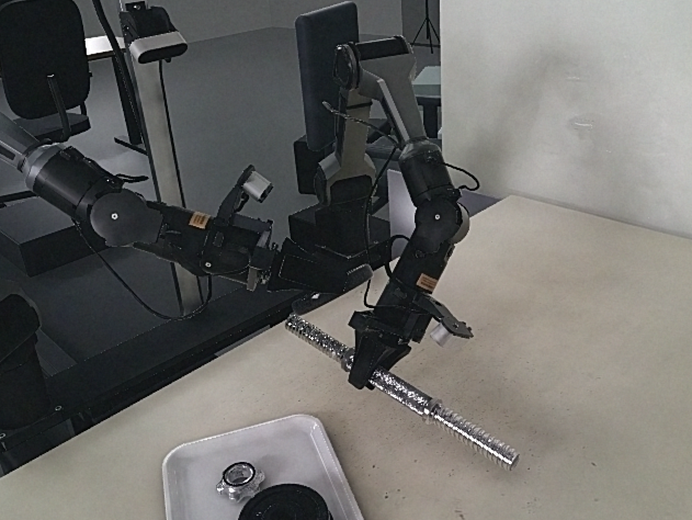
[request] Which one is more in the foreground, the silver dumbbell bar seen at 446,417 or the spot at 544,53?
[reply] Measured from the camera, the closer of the silver dumbbell bar seen at 446,417 and the spot at 544,53 is the silver dumbbell bar seen at 446,417.
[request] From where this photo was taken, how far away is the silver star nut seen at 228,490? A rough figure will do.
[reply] From where the picture was taken, the silver star nut seen at 228,490 is about 77 centimeters away.
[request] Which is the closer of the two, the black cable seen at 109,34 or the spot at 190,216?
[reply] Of the spot at 190,216 and the black cable seen at 109,34, the one nearer the lens is the spot at 190,216.
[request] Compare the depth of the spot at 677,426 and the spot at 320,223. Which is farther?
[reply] Between the spot at 320,223 and the spot at 677,426, the one that lies farther from the camera is the spot at 320,223.
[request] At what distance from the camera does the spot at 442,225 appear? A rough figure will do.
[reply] The spot at 442,225 lies at roughly 82 centimeters from the camera.
